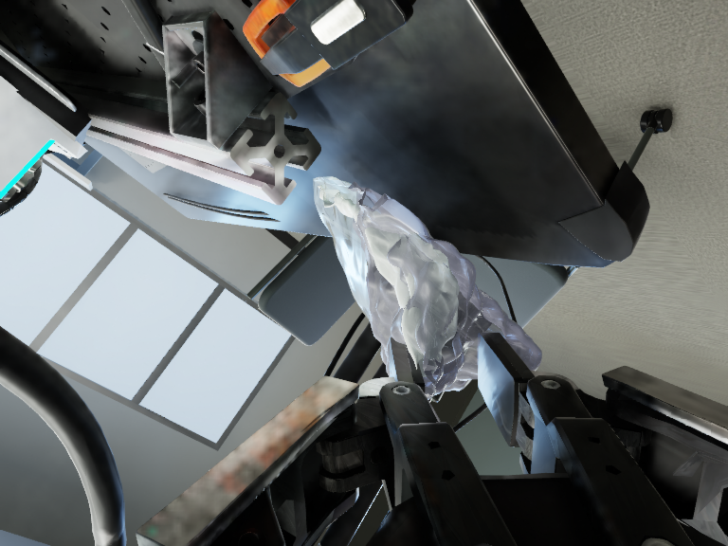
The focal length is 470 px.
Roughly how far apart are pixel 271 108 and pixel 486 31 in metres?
0.112

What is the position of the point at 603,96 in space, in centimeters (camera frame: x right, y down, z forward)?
(55.3, -40.9, 108.4)

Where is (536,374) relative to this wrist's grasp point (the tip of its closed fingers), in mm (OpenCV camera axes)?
(22, -1, -29)

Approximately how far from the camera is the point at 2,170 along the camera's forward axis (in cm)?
33.3

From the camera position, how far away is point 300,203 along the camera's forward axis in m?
0.407

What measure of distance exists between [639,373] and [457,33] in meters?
0.110

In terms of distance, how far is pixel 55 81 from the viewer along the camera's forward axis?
1.376ft

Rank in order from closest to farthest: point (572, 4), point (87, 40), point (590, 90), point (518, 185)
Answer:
point (518, 185) → point (87, 40) → point (572, 4) → point (590, 90)

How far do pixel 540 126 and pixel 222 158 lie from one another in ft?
0.460

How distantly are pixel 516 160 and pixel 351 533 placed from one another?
0.235m

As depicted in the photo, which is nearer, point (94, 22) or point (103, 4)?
point (103, 4)

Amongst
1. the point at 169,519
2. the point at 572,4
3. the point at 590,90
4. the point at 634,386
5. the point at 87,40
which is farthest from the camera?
the point at 590,90

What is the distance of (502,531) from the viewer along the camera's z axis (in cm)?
7.2

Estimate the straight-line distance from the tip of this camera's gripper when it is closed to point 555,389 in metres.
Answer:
0.053

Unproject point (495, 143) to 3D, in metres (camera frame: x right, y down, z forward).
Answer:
(0.050, -0.049, 0.179)

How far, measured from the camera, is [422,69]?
0.167m

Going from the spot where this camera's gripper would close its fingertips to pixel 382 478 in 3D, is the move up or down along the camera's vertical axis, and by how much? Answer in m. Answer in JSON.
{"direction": "down", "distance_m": 0.021}

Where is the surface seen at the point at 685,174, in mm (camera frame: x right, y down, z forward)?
(783, -239, 1141)

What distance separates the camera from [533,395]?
0.119 m

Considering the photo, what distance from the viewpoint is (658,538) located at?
70 mm

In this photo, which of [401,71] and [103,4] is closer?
[401,71]

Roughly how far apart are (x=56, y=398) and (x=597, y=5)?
1.120 metres

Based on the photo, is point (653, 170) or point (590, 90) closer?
point (590, 90)

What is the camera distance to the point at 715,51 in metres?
0.860

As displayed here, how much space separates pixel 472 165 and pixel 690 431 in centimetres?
12.9

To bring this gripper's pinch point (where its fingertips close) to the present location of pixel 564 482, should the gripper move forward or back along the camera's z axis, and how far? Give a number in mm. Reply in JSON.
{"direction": "back", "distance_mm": 77}

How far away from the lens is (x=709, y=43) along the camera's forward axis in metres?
0.853
